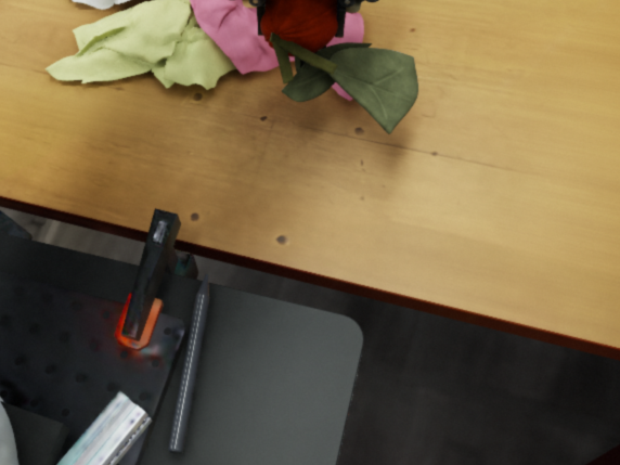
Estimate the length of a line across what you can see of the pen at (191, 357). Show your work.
Real size ≈ 13.9 cm
Edge pixels: (175, 454), (206, 274)
Size in the image = sqrt((206 - 175)^2 + (454 - 274)^2) = 183 px
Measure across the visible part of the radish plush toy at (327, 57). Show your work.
Real size ≈ 14.6 cm
Edge pixels: (265, 2), (400, 121)
Size in the image = sqrt((400 - 265)^2 + (121 - 2)^2) = 180 px
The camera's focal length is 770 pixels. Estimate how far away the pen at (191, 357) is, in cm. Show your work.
Depth = focal length * real size / size in the image = 770 * 13.9 / 183 = 58.5 cm
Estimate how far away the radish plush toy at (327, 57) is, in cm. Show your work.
Depth = focal length * real size / size in the image = 770 * 14.6 / 180 = 62.5 cm
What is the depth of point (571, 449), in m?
1.375
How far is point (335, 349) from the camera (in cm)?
57.8
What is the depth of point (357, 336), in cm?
58.1
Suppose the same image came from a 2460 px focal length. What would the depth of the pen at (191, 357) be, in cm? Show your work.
Depth = focal length * real size / size in the image = 2460 * 13.9 / 183 = 186.9 cm
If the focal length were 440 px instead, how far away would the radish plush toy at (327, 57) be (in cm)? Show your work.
Depth = focal length * real size / size in the image = 440 * 14.6 / 180 = 35.7 cm
